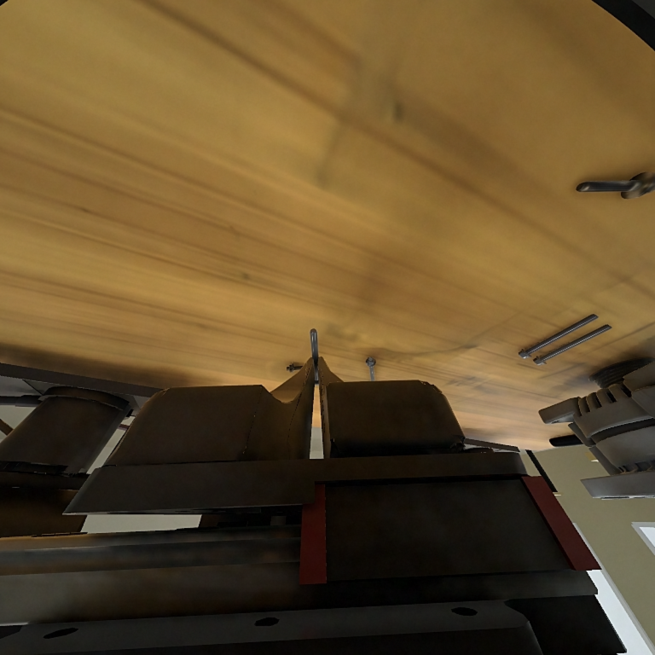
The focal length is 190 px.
the through bolt seen at (x=540, y=345) range from camera (inches): 7.3
the spot at (x=20, y=433) depth (inches): 6.1
range to the spot at (x=483, y=594) (inches): 0.9
camera-to-spot at (x=335, y=379) distance (inches): 3.6
